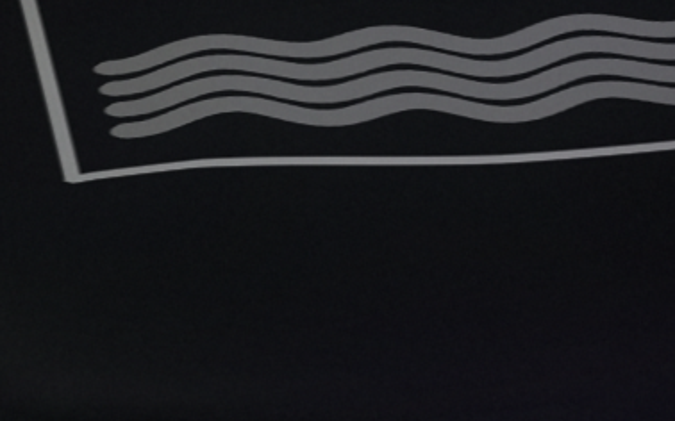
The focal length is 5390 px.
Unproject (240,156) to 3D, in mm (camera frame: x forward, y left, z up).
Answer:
(572, 10, 6)

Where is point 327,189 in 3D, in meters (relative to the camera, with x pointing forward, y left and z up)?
(0.569, 0.001, 0.002)

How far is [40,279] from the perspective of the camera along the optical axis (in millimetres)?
554

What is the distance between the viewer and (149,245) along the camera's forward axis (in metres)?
0.56

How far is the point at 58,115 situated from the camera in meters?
0.58

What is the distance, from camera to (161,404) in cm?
54.1

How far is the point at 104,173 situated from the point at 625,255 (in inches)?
2.20

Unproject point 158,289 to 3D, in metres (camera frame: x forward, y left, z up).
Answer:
(0.553, 0.018, -0.008)

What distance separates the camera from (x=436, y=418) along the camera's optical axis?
0.55 m

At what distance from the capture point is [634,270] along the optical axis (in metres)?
0.56

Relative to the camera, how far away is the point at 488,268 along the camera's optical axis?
0.56 m

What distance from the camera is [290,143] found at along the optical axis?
1.886ft

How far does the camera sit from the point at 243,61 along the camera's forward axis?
588 millimetres

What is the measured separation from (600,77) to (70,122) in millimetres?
59
